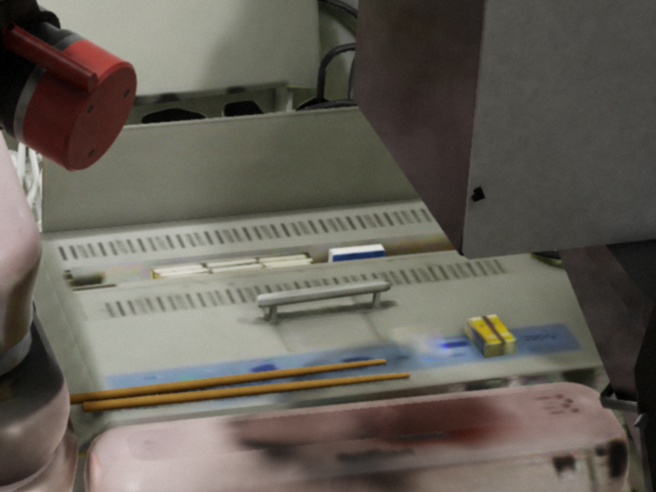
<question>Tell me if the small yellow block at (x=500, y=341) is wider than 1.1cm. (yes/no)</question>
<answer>yes</answer>
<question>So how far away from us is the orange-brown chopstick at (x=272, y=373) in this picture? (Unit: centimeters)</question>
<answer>approximately 194cm</answer>
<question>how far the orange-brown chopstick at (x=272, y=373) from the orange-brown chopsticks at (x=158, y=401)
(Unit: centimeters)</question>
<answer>approximately 8cm</answer>
